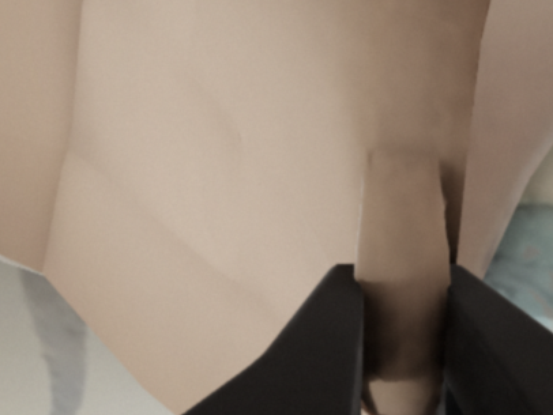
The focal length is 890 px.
Of point (245, 231) and point (552, 17), is the latter farther from the camera?
Answer:
yes
What's the camera's distance to point (367, 191) (centimeters)? Round it. Number only.
Answer:
9
Give me the direct distance from point (245, 231) to point (552, 17). Give it in centimeters. Round it. Number only.
Answer:
8
